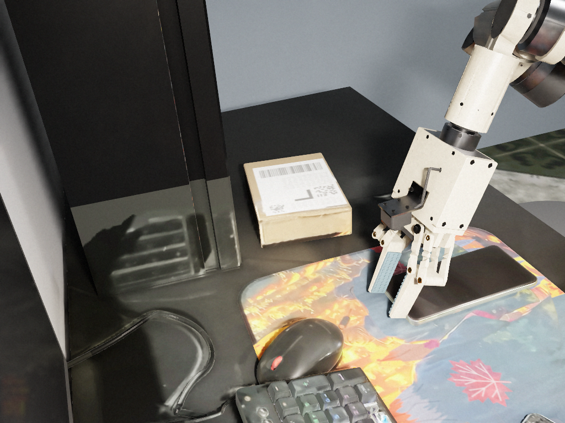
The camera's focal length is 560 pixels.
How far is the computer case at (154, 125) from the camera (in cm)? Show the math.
True size ≈ 18.0 cm
Endpoints: (51, 149), (220, 110)
Size in pixels = sqrt((220 - 51)^2 + (149 - 110)^2) = 173 px
Distance from the camera = focal length * true size / size in pixels = 560 * 18.0 / 173 = 58.3 cm
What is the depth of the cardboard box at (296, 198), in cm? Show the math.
True size ≈ 12.9 cm
Endpoints: (250, 206), (342, 191)
Size in pixels = sqrt((342 - 250)^2 + (206 - 191)^2) = 93 px
Distance from the camera = focal length * true size / size in pixels = 560 * 12.9 / 93 = 77.7 cm
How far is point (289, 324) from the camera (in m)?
0.627
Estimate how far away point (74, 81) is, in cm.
55.6
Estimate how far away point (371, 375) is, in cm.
55.7
